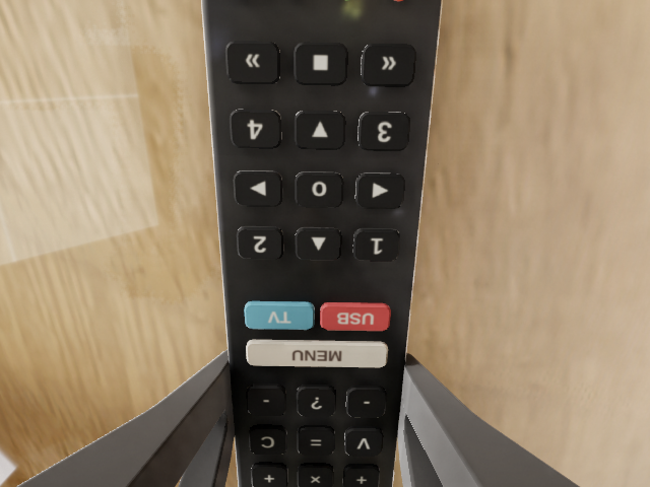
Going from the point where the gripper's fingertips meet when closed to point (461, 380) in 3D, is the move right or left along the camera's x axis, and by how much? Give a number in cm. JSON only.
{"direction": "right", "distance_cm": 4.3}

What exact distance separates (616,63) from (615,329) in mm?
73

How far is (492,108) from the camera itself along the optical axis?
0.104m

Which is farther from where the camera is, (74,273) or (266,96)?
(74,273)

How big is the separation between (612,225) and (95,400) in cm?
15.7

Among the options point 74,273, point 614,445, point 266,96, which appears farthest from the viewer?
point 614,445

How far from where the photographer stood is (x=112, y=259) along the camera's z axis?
0.118 m

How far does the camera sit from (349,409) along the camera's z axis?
0.332 ft

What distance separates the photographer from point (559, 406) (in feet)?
0.450

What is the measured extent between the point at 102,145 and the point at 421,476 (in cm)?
10.5

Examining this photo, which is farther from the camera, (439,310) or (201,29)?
(439,310)

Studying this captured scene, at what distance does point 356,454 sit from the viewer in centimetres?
10.6

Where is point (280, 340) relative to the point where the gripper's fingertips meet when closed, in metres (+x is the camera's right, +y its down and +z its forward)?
(-0.008, -0.011, -0.016)

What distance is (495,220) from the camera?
11.4 centimetres

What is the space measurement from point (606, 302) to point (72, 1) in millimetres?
154

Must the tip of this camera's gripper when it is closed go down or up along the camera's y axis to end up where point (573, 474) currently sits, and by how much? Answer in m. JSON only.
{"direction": "down", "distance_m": 0.046}

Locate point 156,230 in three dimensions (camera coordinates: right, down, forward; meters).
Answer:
(-0.044, -0.003, 0.115)

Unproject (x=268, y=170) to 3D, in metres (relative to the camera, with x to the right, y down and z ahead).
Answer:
(-0.011, -0.014, 0.082)

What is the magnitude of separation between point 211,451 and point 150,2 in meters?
0.098

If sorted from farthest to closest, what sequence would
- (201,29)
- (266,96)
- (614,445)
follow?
(614,445)
(201,29)
(266,96)

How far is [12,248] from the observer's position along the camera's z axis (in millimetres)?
116

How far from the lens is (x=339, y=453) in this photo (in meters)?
0.108

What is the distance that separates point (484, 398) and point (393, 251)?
77 millimetres

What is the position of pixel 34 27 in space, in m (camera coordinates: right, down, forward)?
(-0.064, -0.048, 0.097)

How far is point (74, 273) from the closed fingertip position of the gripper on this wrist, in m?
0.071

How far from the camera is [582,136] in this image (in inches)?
4.18

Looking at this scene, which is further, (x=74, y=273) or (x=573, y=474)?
(x=573, y=474)
